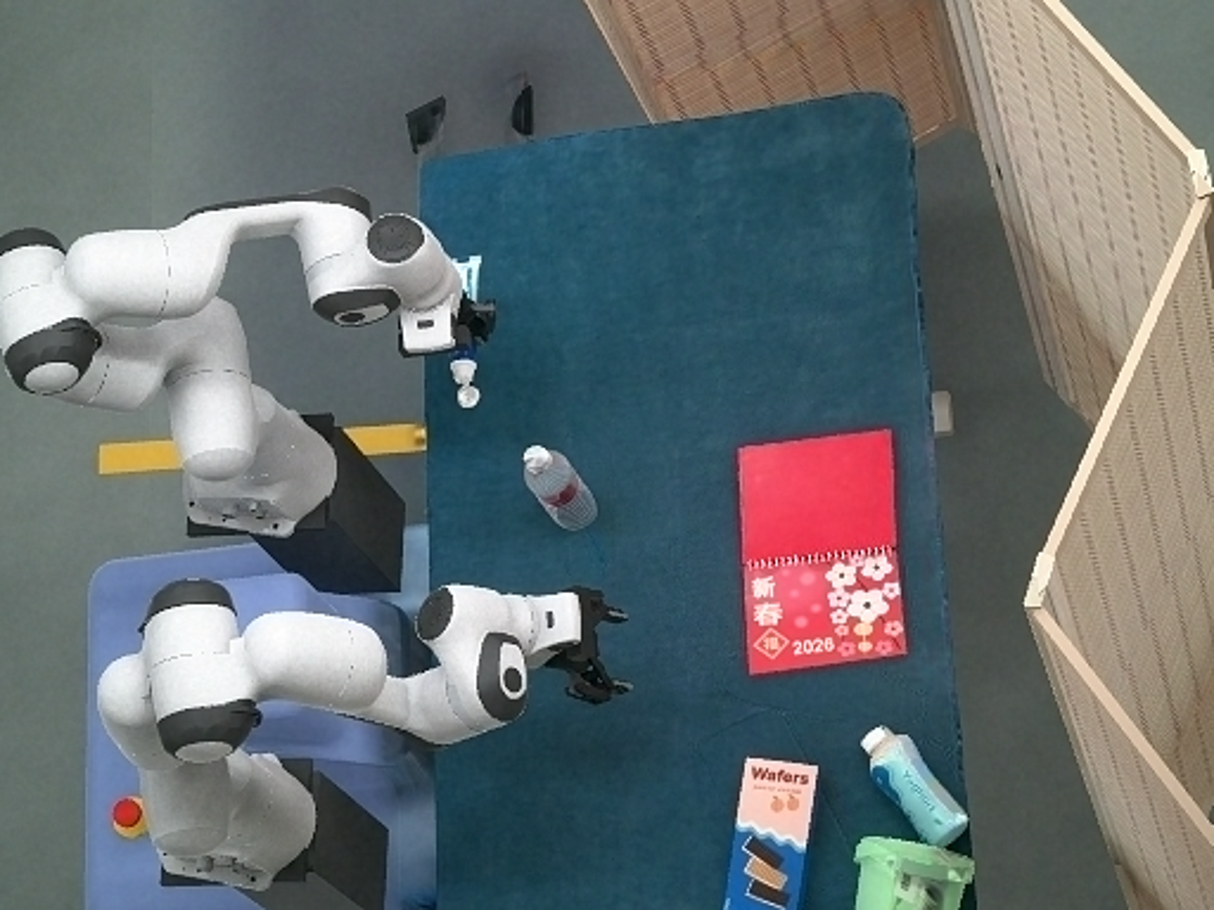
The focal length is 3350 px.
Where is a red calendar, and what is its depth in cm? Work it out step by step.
Position in the image: (828, 629)
Endpoints: (812, 438), (828, 665)
Span in pixels = √((828 − 812)² + (665 − 438)²) = 228 px
True span ≈ 31.6 cm
Depth = focal length × true span ÷ span in pixels = 3350 × 31.6 ÷ 228 = 464.3 cm
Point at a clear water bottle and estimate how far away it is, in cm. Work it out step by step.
Position in the image: (574, 505)
Endpoints: (543, 504), (579, 478)
Span in pixels = √((579 − 543)² + (504 − 478)²) = 44 px
True span ≈ 6.0 cm
Depth = focal length × true span ÷ span in pixels = 3350 × 6.0 ÷ 44 = 456.8 cm
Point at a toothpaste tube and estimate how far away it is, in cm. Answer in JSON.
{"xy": [465, 359], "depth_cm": 445.9}
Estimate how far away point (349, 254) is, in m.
4.210
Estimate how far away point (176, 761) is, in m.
4.074
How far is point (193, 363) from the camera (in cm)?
434.9
